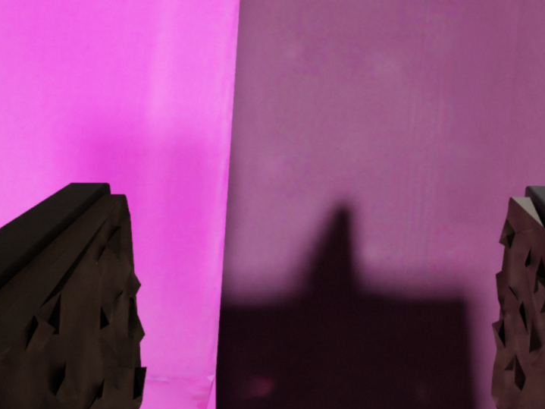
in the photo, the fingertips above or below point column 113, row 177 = below
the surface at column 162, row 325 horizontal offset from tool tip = left 36 millimetres
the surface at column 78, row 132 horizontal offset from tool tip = left 54 millimetres
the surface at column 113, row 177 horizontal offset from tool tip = left 47 millimetres
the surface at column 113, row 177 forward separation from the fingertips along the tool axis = 82 millimetres
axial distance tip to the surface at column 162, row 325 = 72 millimetres
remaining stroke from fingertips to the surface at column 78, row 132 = 84 millimetres
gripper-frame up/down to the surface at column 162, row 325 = down 37 millimetres
